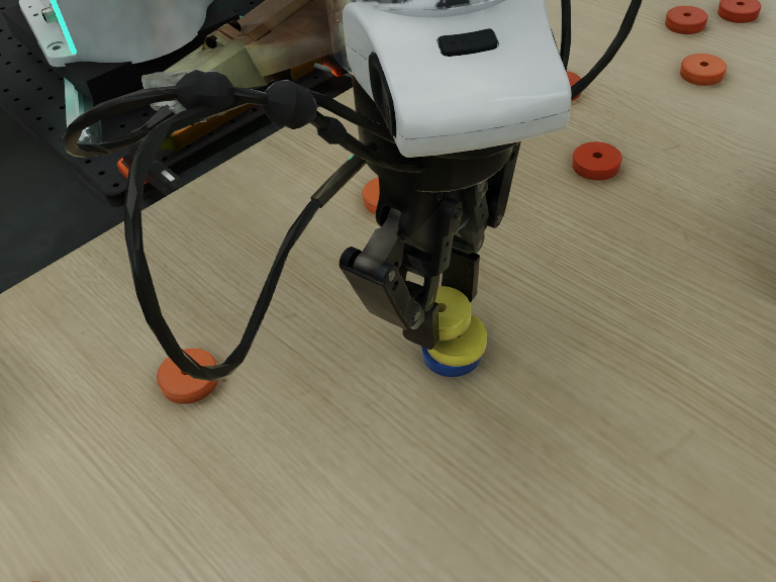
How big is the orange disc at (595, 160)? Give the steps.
Real size ~ 3.6 cm
Edge pixels: (573, 157), (621, 165)
Size in the image = sqrt((621 - 573)**2 + (165 - 157)**2) = 49 px
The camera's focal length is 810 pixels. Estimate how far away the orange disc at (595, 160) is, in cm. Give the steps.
Depth = focal length * real size / size in the image = 810 * 3.6 / 49 = 59.5 cm
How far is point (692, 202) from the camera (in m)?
0.585
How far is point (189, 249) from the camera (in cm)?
59.0
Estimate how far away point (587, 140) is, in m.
0.644
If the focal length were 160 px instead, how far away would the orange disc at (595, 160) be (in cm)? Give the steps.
Depth = focal length * real size / size in the image = 160 * 3.6 / 49 = 11.8 cm
